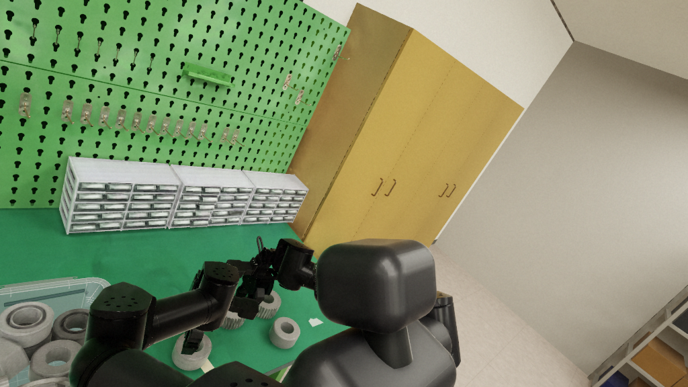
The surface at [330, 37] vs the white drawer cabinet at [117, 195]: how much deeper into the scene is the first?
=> Approx. 0.358 m
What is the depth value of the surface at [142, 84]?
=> Approx. 1.220 m
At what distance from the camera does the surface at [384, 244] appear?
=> Approx. 0.504 m
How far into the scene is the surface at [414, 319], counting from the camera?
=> Approx. 0.488 m
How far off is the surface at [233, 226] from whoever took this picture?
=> Approx. 1.678 m
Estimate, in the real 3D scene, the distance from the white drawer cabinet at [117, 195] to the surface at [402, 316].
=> Approx. 1.169 m
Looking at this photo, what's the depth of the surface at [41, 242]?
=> Approx. 1.136 m
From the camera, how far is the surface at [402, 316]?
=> Approx. 0.458 m
